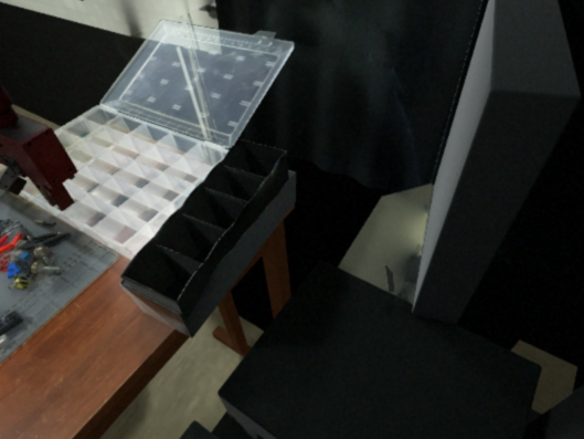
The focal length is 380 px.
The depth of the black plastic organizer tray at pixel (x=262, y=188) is 50 centimeters.
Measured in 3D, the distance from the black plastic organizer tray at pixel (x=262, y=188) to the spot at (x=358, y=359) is 25 centimeters.
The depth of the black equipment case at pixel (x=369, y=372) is 47 centimeters.
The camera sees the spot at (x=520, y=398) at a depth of 44 centimeters.
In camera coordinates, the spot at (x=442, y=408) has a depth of 44 centimeters.
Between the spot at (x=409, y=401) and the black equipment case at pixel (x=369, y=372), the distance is 6 centimeters.
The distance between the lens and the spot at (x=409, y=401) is 45 centimeters.
